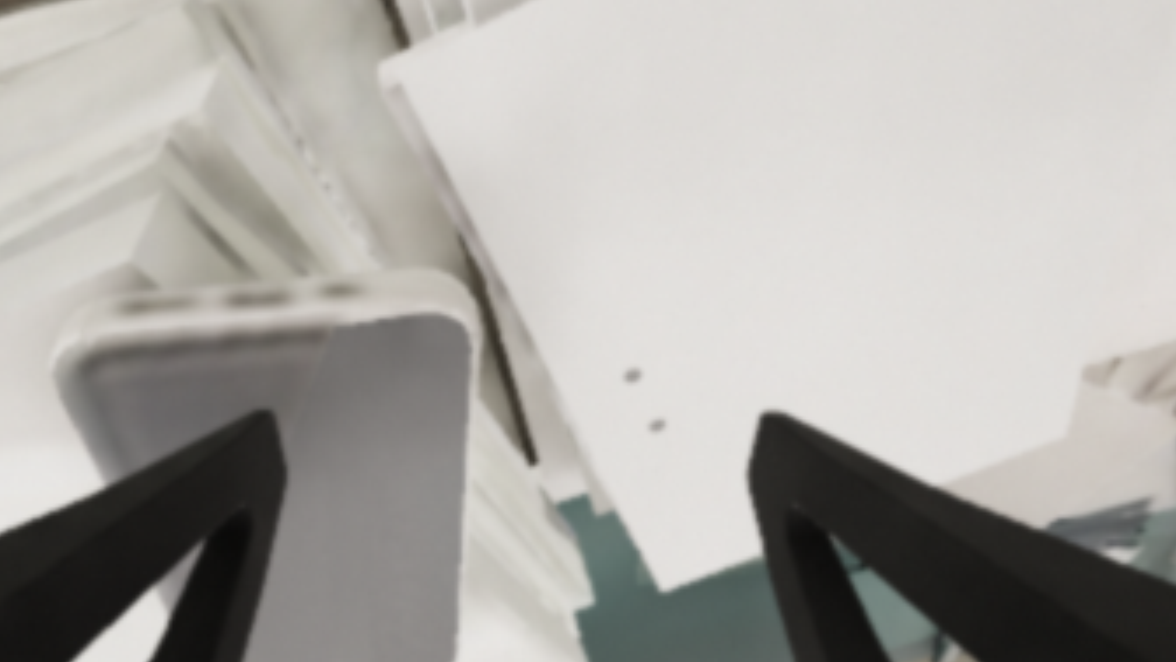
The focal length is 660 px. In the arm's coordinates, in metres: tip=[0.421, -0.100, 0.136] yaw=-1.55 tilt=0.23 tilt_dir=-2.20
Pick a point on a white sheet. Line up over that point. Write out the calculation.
White sheet: at (890, 166)
Going straight down, the gripper lands at: (456, 211)
Offset right in the picture ≈ 0.110 m
Offset up in the picture ≈ 0.008 m
Picture right, in the arm's axes = (cos(yaw), sin(yaw)) = (cos(-1.55), sin(-1.55)) = (0.021, -1.000)
Picture up, in the arm's axes = (-sin(yaw), cos(yaw)) = (1.000, 0.021)
Move = offset right × picture right + offset up × picture up = 0.110 × (0.021, -1.000) + 0.008 × (1.000, 0.021) = (0.010, -0.110) m
Target = tip + move = (0.421, -0.100) + (0.010, -0.110) = (0.431, -0.210) m
Length of the move = √(0.010² + (-0.110)²) = 0.110 m
Lined up before the move (within 0.02 m)? 0.110 ≥ 0.02, so no
